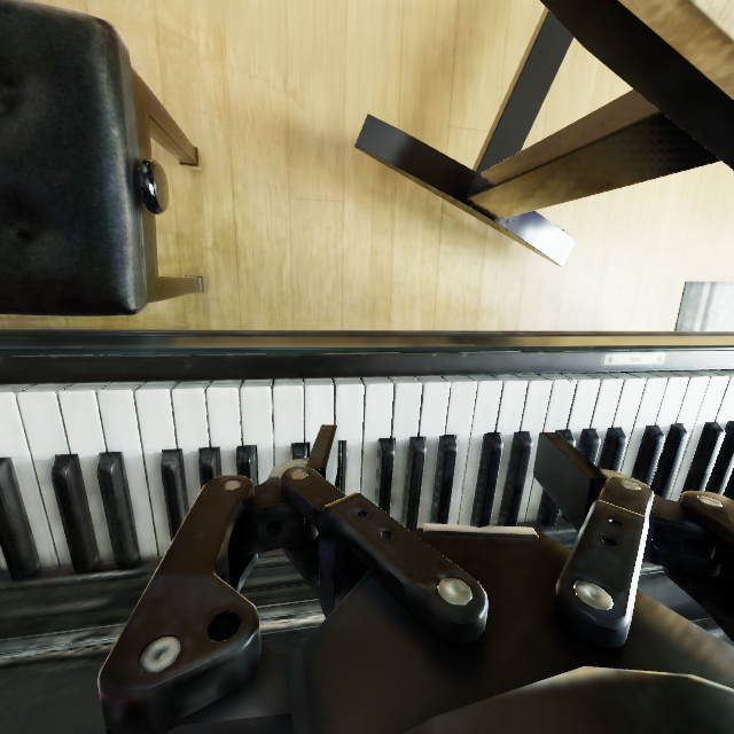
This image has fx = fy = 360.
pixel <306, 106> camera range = 876 mm
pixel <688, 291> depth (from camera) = 1196 mm
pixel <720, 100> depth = 332 mm
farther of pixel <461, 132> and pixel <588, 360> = pixel <461, 132>
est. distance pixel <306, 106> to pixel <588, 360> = 907 mm
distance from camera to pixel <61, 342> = 276 mm
